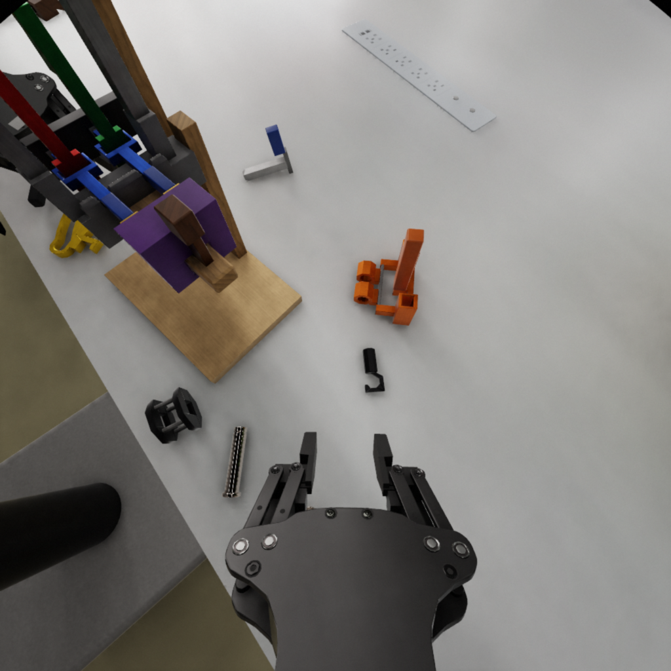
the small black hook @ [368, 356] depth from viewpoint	29.2 cm
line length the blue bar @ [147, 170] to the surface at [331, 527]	22.2 cm
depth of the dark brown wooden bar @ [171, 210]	14.1 cm
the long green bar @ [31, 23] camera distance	13.4 cm
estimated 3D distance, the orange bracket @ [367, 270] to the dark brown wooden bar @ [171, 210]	20.9 cm
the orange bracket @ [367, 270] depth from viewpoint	31.6 cm
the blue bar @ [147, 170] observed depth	18.1 cm
